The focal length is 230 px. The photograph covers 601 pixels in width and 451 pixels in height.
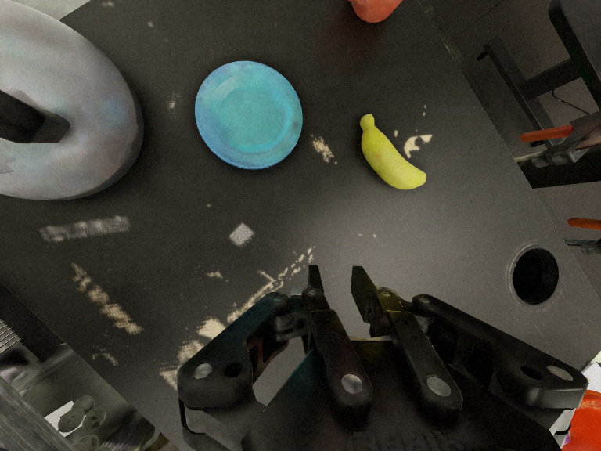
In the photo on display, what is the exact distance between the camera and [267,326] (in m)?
0.121

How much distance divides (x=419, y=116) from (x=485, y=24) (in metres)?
1.431

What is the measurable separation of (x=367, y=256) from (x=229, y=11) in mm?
283

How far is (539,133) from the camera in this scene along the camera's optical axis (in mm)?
423

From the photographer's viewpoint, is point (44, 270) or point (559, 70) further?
point (559, 70)

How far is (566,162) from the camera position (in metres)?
0.346

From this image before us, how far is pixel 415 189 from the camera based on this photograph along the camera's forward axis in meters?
0.260

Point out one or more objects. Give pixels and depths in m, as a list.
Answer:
- blue plate (264, 106): 0.220 m
- yellow banana toy (375, 146): 0.224 m

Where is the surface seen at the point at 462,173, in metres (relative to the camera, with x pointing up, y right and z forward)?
(0.062, 0.193, 0.270)

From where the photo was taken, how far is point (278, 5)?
8.97 inches

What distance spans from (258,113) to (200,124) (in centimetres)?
5.4

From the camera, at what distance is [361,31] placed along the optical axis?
0.243 meters

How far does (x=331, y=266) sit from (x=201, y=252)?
13.4 centimetres

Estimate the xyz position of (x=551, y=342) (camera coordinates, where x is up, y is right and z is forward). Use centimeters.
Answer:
(-15.5, 33.2, 30.1)

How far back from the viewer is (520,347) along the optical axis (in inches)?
3.40

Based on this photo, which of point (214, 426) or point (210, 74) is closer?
point (214, 426)

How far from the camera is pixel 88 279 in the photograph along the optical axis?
208mm

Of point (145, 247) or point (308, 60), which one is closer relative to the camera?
point (145, 247)
